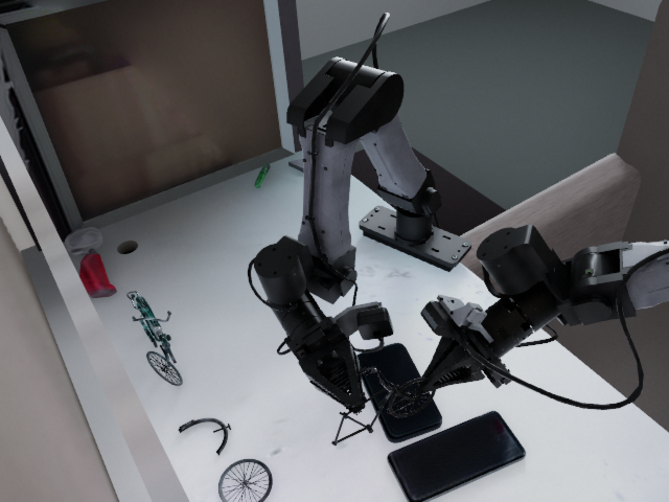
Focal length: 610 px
The green model bicycle at <150, 316> lies at roughly 88 cm from the camera.
The distance from the camera to the black phone at <476, 459> is 76 cm.
The depth offset of point <281, 317> relative to point <579, 304> is 14 cm.
In this image, the depth of point <307, 275> is roughly 81 cm.
From the viewpoint of this photo, point <163, 493> is 15 cm away.
